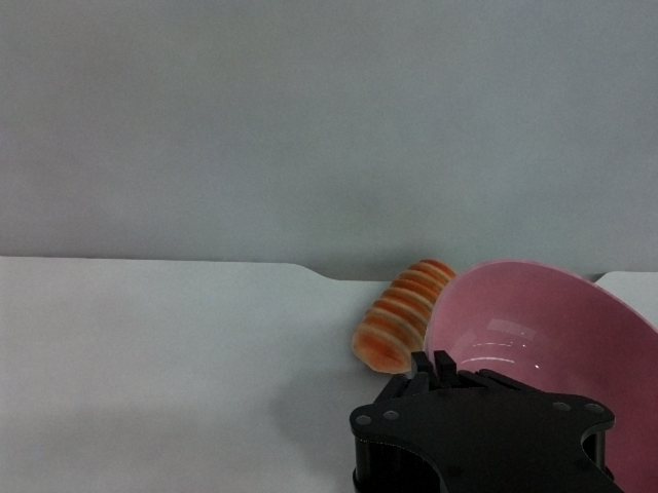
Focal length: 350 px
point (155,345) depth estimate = 32.1 centimetres
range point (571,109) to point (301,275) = 29.5 centimetres
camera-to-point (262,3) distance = 23.4 centimetres
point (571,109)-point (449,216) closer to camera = point (571,109)
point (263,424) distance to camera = 28.3 centimetres
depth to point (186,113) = 28.1 centimetres
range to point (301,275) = 39.8 centimetres
